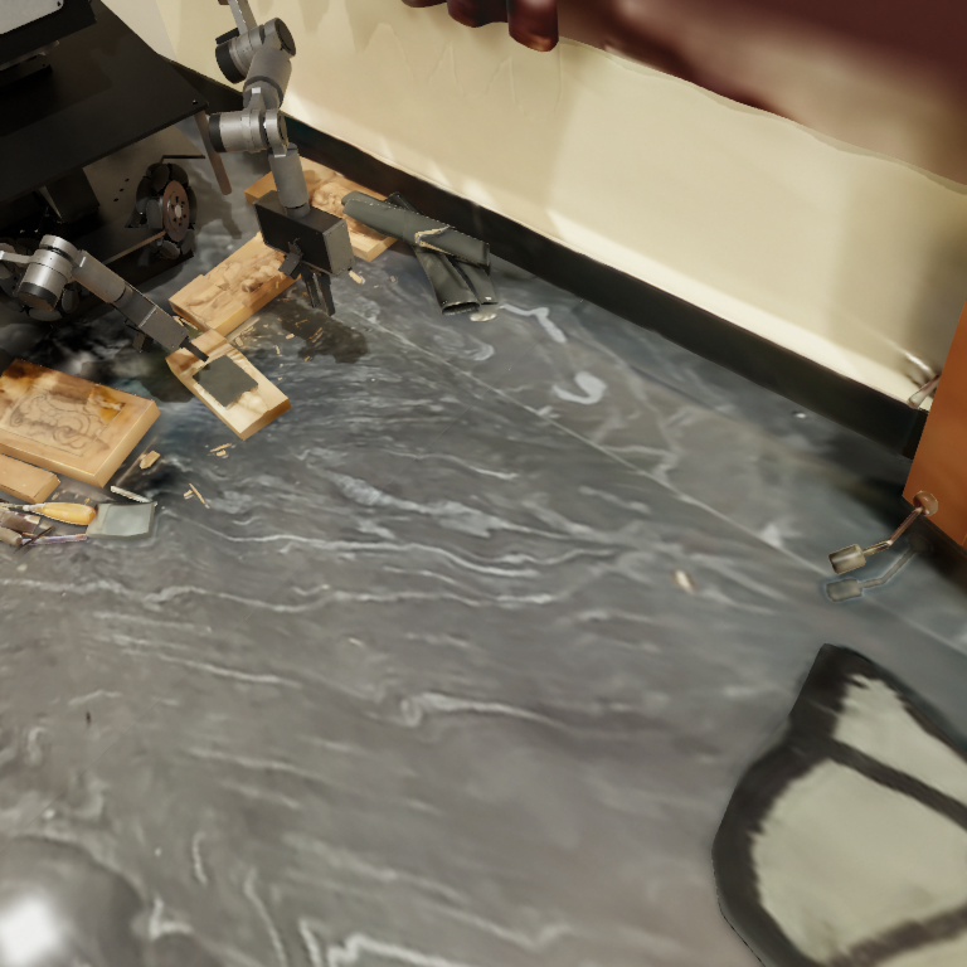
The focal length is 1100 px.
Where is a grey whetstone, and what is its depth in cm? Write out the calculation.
Position in the image: (141, 518)
Endpoints: (92, 521), (153, 521)
Size in pixels = 153 - 92 = 61 px
Physical size ≈ 10.0 cm
Distance from the camera = focal length · physical size / size in pixels = 1100 · 10.0 / 61 = 180.3 cm
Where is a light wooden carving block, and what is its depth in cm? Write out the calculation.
Position in the image: (242, 421)
Endpoints: (206, 405), (249, 361)
Size in pixels = √((249 - 206)² + (405 - 361)²) = 62 px
Physical size ≈ 10.7 cm
Distance from the camera = focal length · physical size / size in pixels = 1100 · 10.7 / 62 = 189.8 cm
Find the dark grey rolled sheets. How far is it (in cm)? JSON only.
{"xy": [419, 224], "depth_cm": 200.9}
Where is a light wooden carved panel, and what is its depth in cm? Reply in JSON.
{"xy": [92, 412], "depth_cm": 185.9}
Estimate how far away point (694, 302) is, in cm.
176.4
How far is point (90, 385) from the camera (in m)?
1.895
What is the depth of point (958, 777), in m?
1.352
